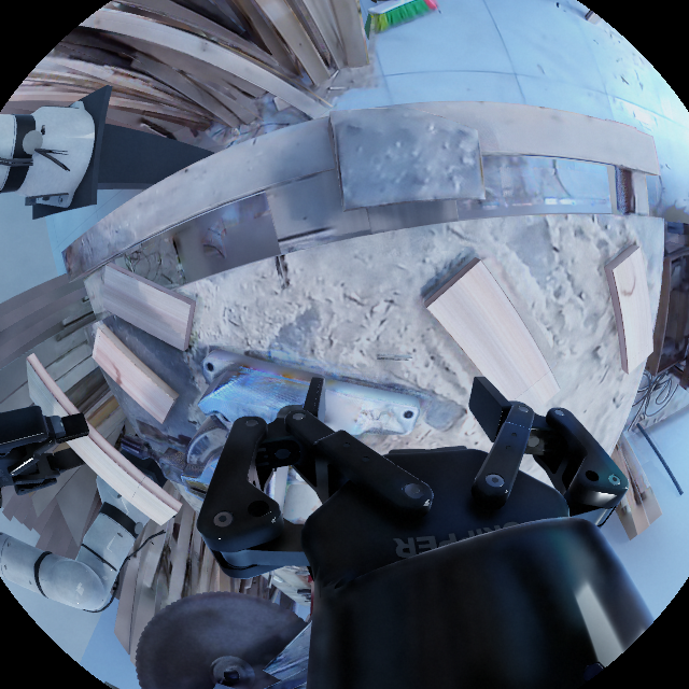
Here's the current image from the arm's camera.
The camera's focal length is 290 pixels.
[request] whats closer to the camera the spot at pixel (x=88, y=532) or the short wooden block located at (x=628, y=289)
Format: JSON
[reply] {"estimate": "short wooden block located at (x=628, y=289)"}
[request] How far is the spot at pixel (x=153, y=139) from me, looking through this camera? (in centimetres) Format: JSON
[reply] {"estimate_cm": 39.8}
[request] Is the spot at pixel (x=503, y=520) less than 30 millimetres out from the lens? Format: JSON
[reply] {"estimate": false}
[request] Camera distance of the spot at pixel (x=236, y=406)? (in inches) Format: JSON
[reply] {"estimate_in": 11.6}
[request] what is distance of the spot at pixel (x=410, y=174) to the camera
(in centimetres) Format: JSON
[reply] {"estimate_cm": 21.2}
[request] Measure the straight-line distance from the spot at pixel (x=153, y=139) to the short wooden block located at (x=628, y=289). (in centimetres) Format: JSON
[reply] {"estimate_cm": 88.2}
